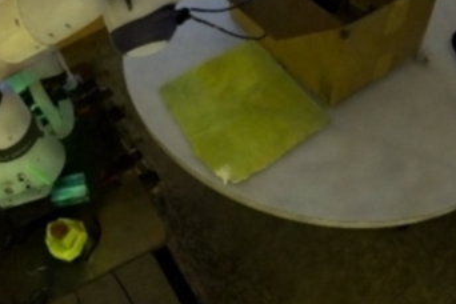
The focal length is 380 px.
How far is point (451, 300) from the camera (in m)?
1.295
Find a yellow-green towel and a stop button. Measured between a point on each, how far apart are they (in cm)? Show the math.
Yellow-green towel: pixel (247, 103), depth ≈ 93.8 cm
Stop button: pixel (66, 247), depth ≈ 62.0 cm
Offset in the image plane ≈ 43.7 cm
Depth offset = 93.8 − 62.0 = 31.8 cm
Distance = √(offset in the image plane² + depth offset²) = √(43.7² + 31.8²) = 54.0 cm
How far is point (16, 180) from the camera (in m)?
0.655
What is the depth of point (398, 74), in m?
1.018
